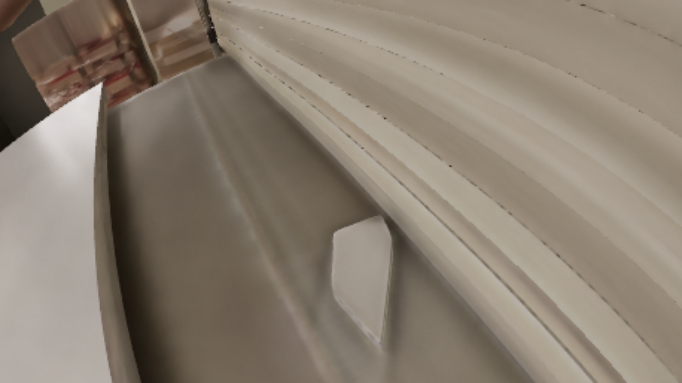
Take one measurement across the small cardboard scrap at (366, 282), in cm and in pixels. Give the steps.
Physical span ≈ 1.3 cm
Endpoints: (332, 282), (389, 282)
Span in the image = 389 − 332 = 57 px
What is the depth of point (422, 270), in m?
0.08
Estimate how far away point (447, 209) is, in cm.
6.6
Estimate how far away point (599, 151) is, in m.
0.03
